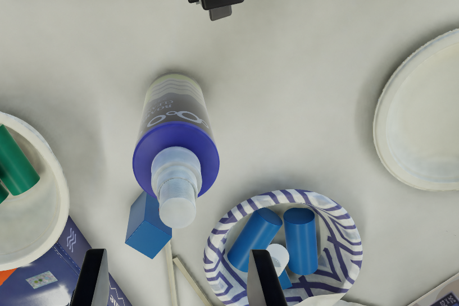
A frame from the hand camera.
Query: fingertips to the green cylinder at (18, 173), forward component along the tool axis only? [cm] Leave out the unit.
Result: 19.5
Query: From the jaws, how far left or right is the spray bottle at (172, 128)? [cm]
Result: left 0.2
Query: Compute the displacement from the fingertips to the plate at (457, 76) in the end-effector frame. [cm]
Result: right 24.6; up 1.8; forward 22.1
Query: left or right of the gripper, the green cylinder at (18, 173)?
Result: left
